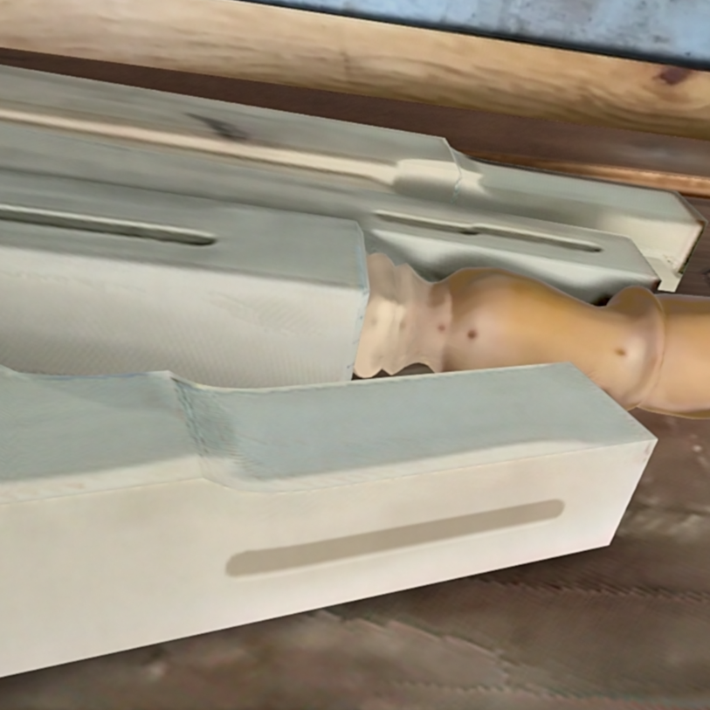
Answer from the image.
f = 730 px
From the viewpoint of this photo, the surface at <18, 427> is 204 mm away.
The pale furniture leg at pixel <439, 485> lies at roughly 237 mm from the camera.
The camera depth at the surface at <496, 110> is 1313 mm.
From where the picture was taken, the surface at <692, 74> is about 1340 mm away.
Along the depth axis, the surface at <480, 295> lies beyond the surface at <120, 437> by 128 mm.
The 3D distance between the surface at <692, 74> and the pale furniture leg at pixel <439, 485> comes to 1369 mm.
